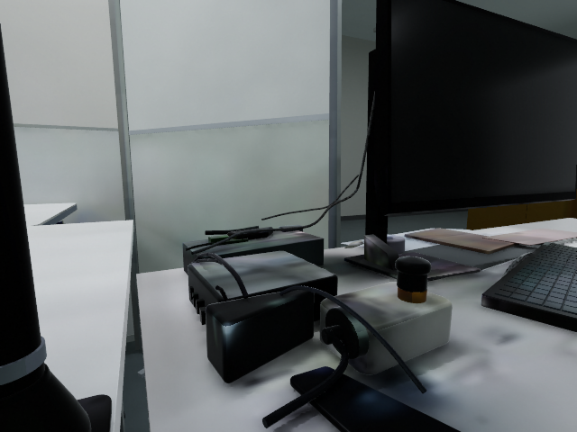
- Which one's nearer, the pink folder at [535, 235] or the keyboard at [544, 291]? Return JSON.
- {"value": "keyboard"}
- Estimate the distance that separates the power brick at [269, 327] and the surface at [176, 158]. [cm] Return JSON.
- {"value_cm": 112.5}
- Order the notebook at [480, 247] and the power brick at [269, 327] by distance to the camera: which is closest? Return JSON.
- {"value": "power brick"}
- Which is nearer to us in this shot, the monitor at [479, 113] or the surface at [34, 350]? Return JSON.
- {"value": "surface at [34, 350]"}
- Find the depth of the surface at [82, 160]. [cm] Return JSON.
- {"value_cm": 136.8}
